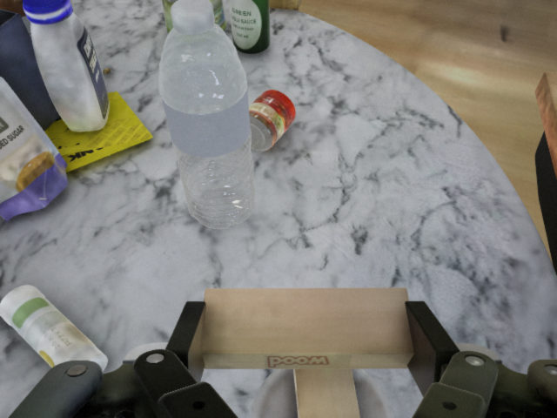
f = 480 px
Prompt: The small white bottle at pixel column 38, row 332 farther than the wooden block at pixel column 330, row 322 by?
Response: Depth difference is 17.5 cm.

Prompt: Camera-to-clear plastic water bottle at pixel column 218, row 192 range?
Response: It's about 39.6 cm away.

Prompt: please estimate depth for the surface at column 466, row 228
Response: I'd estimate 43.6 cm.

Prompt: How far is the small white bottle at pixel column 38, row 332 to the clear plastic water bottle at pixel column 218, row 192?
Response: 16.7 cm

